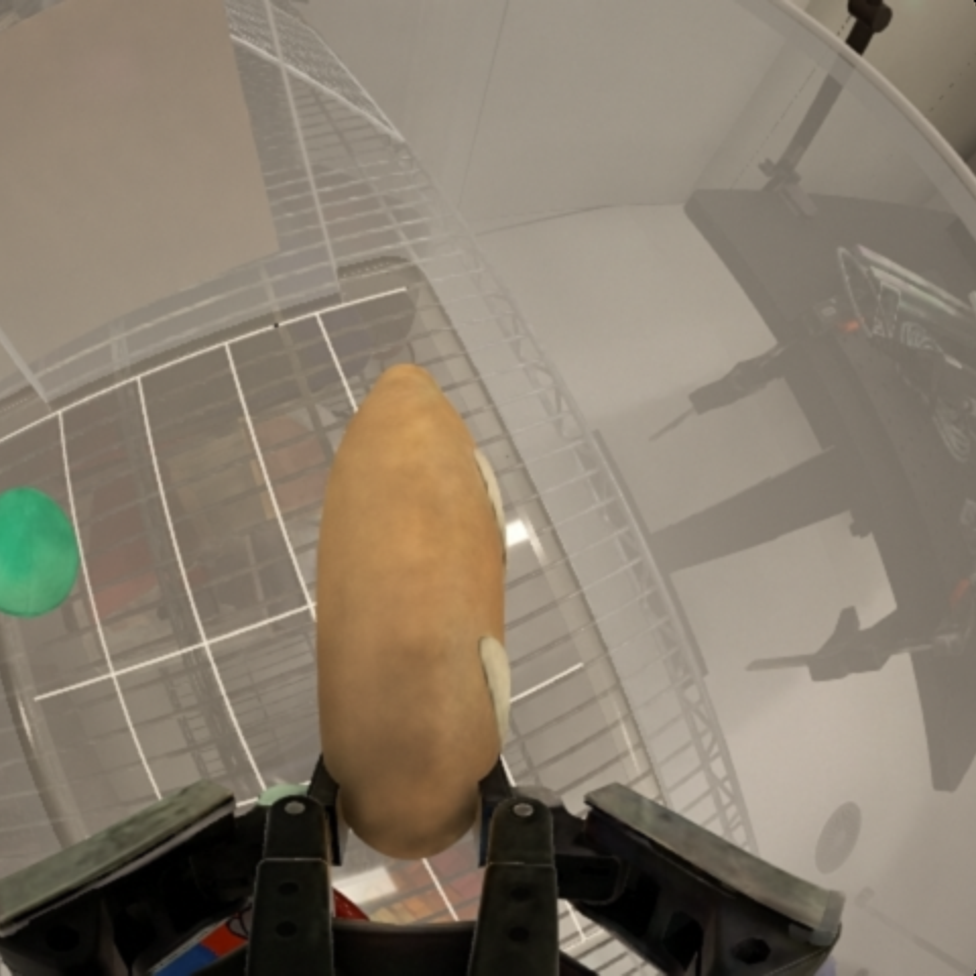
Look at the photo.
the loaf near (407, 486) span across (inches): 1.8
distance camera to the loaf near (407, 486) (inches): 4.5
